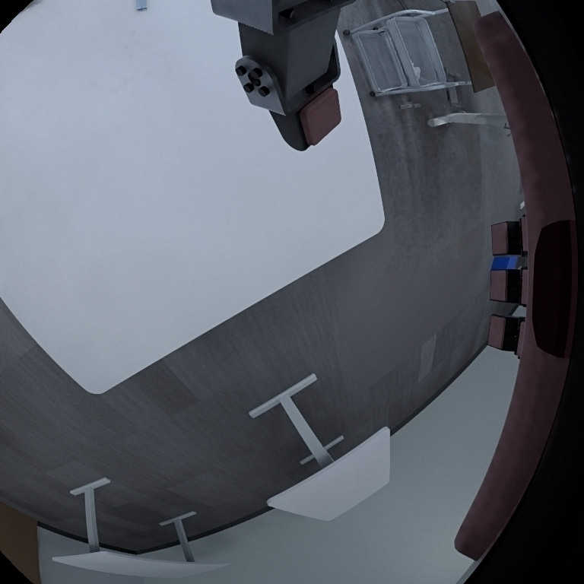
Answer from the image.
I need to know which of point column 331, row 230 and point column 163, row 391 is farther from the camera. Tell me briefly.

Point column 163, row 391 is deeper.

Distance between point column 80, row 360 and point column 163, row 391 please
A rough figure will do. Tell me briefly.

Estimated: 118 centimetres.

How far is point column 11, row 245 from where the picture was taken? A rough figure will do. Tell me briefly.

About 27 centimetres from the camera.

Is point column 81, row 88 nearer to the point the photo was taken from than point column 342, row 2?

no

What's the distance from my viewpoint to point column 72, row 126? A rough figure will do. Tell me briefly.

25 centimetres.

